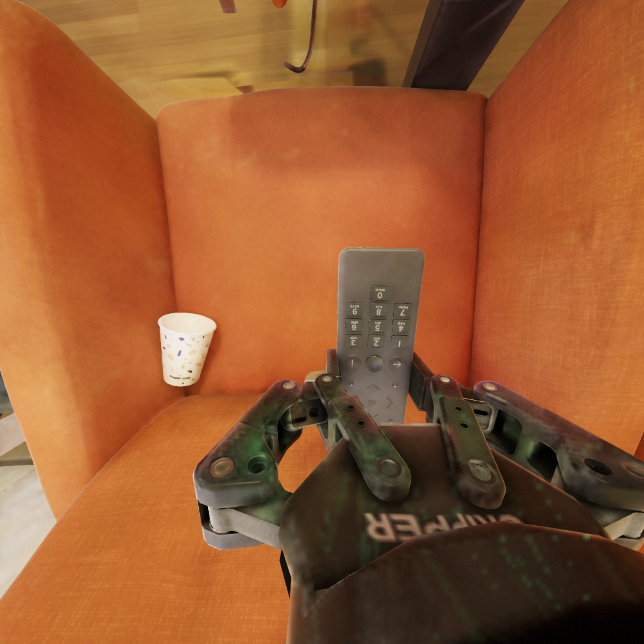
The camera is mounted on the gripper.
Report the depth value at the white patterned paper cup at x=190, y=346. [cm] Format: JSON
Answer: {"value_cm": 40.4}
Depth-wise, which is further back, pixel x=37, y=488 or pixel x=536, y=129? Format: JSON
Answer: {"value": "pixel x=37, y=488"}
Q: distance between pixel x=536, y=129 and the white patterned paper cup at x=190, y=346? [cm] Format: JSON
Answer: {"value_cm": 55.6}
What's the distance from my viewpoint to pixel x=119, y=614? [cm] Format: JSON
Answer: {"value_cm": 20.7}
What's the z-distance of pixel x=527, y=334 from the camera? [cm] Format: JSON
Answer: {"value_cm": 32.5}
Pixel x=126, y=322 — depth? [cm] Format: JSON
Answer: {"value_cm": 36.9}
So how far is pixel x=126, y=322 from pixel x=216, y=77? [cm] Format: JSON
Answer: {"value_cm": 100.8}
